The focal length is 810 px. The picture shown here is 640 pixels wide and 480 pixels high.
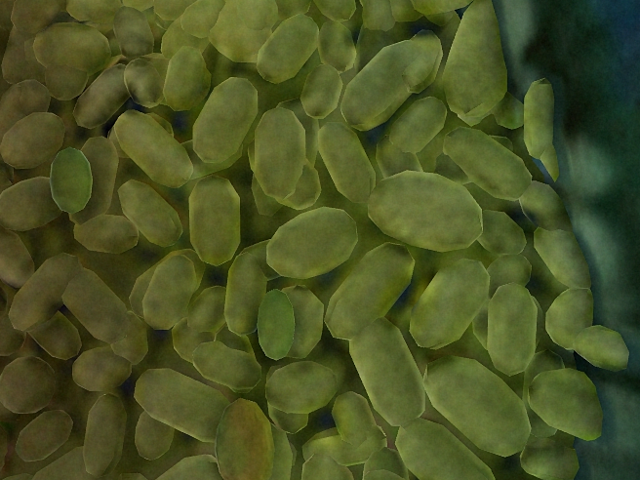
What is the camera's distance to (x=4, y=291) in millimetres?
154

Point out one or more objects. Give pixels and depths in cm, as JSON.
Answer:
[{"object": "loose bean", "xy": [239, 455], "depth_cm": 13.4}]

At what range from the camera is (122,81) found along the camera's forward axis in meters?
0.158

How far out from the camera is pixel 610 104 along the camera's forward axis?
0.113m

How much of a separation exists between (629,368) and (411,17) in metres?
0.075

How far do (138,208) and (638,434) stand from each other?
90 mm

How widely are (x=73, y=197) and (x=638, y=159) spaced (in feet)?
0.303

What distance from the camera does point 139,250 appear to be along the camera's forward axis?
152 millimetres

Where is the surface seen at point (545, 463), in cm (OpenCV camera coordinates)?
(3.7, 3.6, 13.1)

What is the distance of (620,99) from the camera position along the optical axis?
11.0cm

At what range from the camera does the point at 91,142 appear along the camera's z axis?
0.155 meters

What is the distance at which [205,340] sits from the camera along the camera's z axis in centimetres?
14.4

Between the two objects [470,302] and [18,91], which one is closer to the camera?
[470,302]

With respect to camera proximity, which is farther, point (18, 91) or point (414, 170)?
point (18, 91)

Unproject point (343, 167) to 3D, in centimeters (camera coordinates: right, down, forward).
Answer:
(0.4, -1.2, 13.6)

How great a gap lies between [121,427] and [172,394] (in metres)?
0.015

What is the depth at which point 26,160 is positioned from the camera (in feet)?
0.507

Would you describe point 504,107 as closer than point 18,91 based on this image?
Yes
